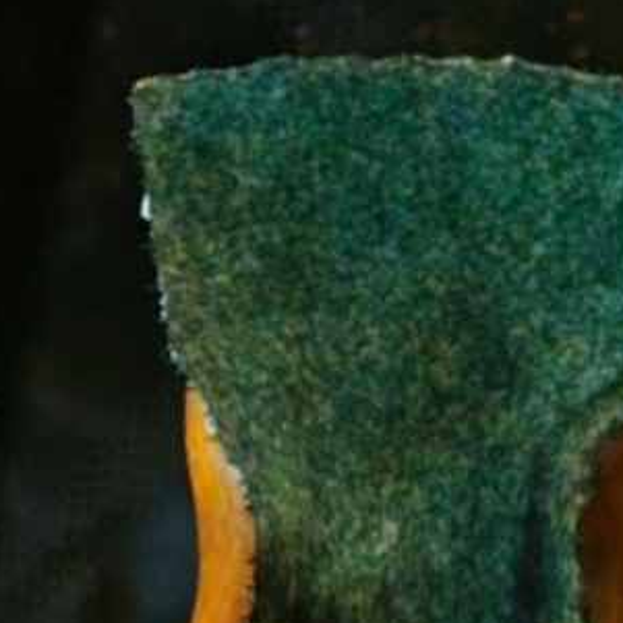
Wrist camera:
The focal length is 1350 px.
### Camera-to-pixel (x=52, y=253) range, in millimetres? Answer in JSON.
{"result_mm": 146}

### From the camera, how far is pixel (x=613, y=21), in millimetres? Answer in JSON.
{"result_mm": 143}

### what is distance of pixel (x=9, y=491) to the camera
Use millimetres. Answer in JSON.
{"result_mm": 145}

### Tell me the distance between the camera and pixel (x=464, y=406). Use millimetres. Answer in JSON.
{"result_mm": 119}

### How far is pixel (x=464, y=406) located from pixel (x=576, y=129), in millimetres? Answer in JSON.
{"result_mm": 26}

### What's the depth to pixel (x=396, y=557), in millimetres? Answer in JSON.
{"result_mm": 120}

### Please report the distance between the lens and pixel (x=576, y=129). Use millimetres. Answer in JSON.
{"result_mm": 114}

